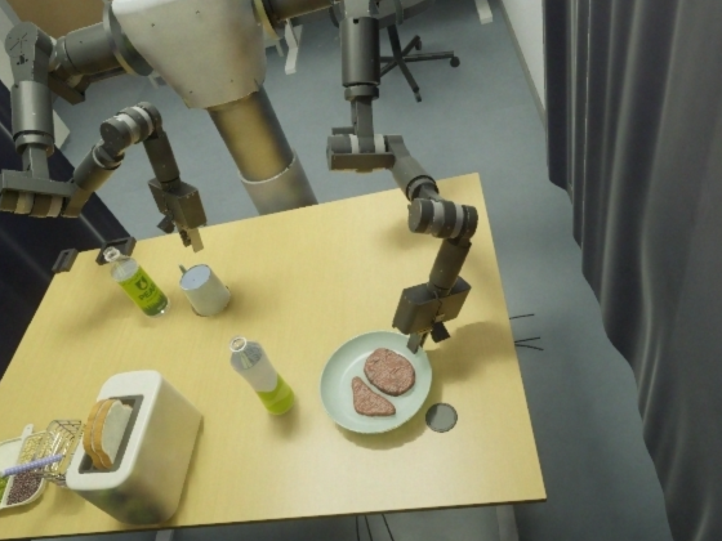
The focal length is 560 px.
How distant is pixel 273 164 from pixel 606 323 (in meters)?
1.18

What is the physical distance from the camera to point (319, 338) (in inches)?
47.07

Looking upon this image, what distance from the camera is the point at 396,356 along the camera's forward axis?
1.08 meters

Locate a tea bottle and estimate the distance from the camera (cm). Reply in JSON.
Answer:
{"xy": [276, 399], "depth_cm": 105.8}

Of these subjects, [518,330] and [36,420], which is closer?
[36,420]

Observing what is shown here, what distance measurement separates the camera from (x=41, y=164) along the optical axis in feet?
3.91

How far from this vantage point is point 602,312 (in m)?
1.87

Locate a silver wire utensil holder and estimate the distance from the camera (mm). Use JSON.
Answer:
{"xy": [40, 474], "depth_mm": 1048}

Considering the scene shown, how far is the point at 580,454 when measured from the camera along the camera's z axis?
5.356 feet

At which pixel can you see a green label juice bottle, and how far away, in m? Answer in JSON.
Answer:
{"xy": [155, 300], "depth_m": 1.335}

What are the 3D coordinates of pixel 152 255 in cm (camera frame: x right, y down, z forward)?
(-58.2, -4.2, 154.5)

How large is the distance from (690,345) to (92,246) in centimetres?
228.5

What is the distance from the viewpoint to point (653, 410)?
1451 mm

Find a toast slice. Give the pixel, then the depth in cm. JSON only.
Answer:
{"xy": [108, 443], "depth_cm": 91.8}

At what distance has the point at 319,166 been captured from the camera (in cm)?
292.8

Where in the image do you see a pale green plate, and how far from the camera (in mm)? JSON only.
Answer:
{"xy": [342, 369], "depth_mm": 1109}

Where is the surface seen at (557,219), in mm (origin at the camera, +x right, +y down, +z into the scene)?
(792, -206, 2248)

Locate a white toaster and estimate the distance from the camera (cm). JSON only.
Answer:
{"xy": [159, 464], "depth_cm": 97.3}

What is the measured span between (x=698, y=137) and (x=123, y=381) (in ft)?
3.55

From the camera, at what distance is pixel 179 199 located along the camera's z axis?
106.9 cm

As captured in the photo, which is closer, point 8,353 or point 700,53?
point 700,53

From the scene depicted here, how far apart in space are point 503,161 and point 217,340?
69.26 inches

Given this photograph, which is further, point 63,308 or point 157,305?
point 63,308
